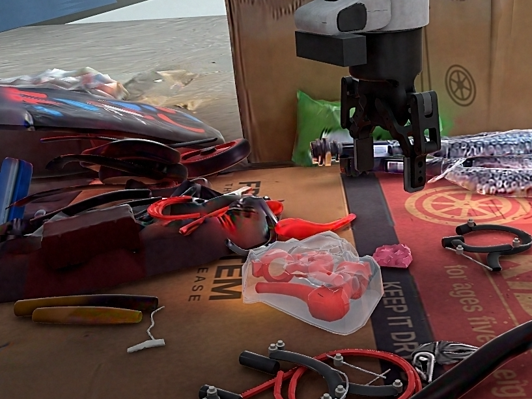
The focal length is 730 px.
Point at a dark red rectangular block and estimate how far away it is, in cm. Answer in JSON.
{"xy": [86, 230], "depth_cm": 78.5}
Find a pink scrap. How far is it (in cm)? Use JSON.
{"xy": [383, 258], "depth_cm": 82.5}
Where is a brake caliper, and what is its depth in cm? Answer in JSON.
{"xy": [215, 398], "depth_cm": 56.4}
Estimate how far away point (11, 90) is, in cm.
110.1
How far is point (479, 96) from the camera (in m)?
1.240
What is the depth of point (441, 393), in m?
0.548
